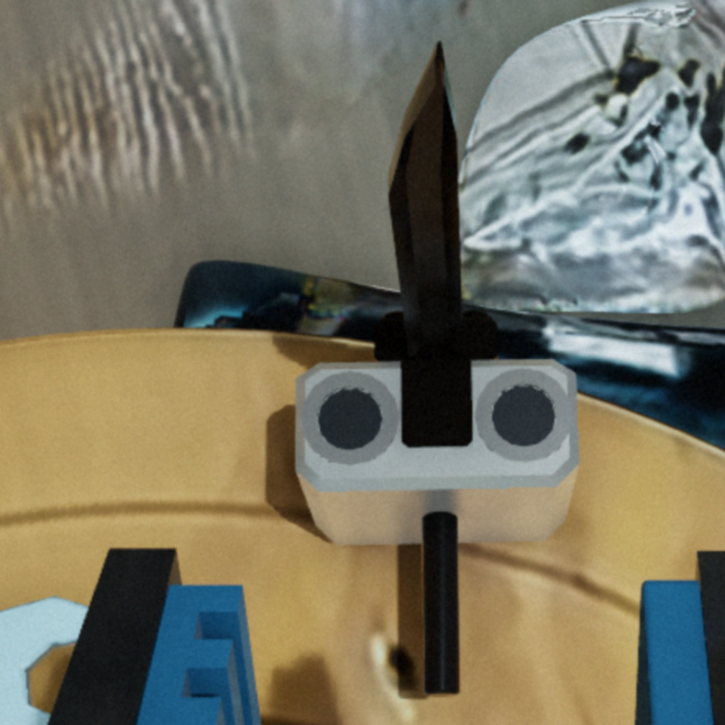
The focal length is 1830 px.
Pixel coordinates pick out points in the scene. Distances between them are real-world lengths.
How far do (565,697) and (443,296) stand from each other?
69 millimetres

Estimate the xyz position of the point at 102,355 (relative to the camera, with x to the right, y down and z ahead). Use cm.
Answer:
(-3.8, -0.1, 27.5)

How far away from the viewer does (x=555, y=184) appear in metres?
0.430

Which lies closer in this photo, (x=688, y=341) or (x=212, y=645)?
(x=212, y=645)

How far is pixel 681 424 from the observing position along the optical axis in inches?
15.69

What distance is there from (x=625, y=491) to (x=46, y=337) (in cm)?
8.9

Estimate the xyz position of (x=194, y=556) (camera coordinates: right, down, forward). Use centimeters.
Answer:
(-2.4, 2.8, 26.5)

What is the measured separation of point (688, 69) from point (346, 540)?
21.7 cm

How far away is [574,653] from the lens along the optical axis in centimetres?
25.8

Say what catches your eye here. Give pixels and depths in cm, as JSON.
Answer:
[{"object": "white block", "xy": [501, 463], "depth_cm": 23.0}]

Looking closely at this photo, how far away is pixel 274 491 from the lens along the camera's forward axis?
268mm

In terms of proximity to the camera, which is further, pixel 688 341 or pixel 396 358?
pixel 688 341

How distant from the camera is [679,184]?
427 millimetres

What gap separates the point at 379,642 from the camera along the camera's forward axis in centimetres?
26.0

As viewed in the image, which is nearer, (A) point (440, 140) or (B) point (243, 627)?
(B) point (243, 627)

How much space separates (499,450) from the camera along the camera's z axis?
0.754ft

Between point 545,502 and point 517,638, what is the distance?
0.030 metres

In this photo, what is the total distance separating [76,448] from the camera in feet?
0.890
